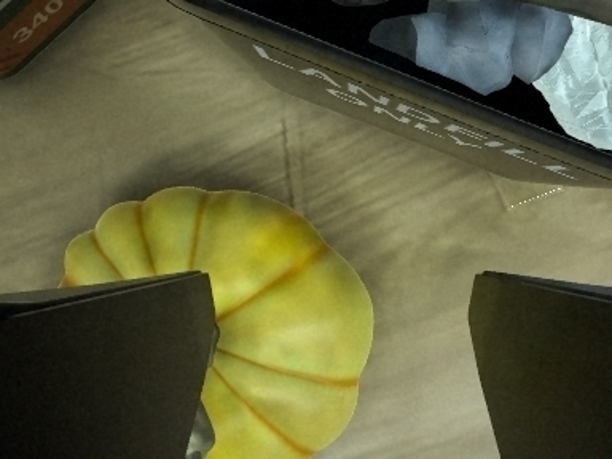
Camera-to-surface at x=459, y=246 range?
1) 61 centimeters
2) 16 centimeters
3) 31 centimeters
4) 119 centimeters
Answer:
3) 31 centimeters
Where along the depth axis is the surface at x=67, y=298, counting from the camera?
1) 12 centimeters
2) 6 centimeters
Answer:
2) 6 centimeters
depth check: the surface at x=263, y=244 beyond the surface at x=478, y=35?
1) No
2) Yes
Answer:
2) Yes
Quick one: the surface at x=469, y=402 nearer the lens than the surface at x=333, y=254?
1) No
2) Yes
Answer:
1) No
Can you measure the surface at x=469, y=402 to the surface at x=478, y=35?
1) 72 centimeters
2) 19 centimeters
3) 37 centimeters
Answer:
2) 19 centimeters
